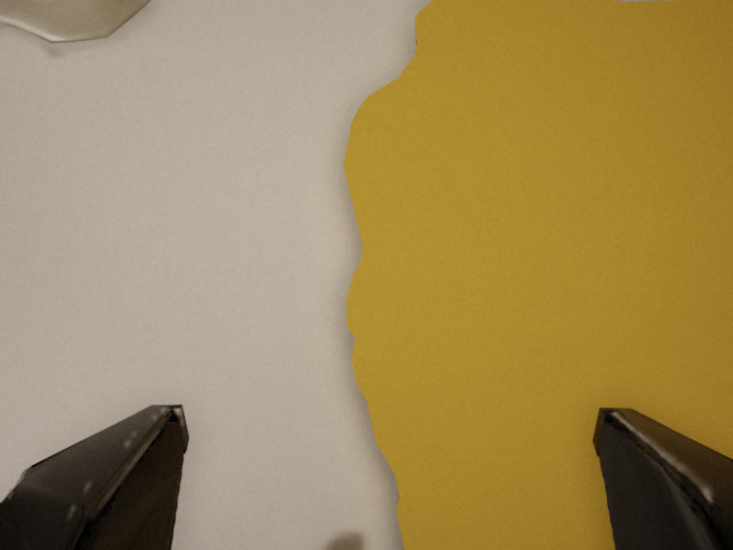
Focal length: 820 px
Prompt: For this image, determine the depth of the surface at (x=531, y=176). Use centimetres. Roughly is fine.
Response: 14 centimetres

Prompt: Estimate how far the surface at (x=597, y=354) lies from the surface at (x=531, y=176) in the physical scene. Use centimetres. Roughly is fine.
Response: 3 centimetres

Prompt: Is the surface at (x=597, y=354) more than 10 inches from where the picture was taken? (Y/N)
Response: N

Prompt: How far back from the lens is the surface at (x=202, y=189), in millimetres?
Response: 147 millimetres

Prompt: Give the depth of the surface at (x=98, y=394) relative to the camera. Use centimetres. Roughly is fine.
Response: 13 centimetres

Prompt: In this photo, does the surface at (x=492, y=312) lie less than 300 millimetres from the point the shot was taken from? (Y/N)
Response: Y

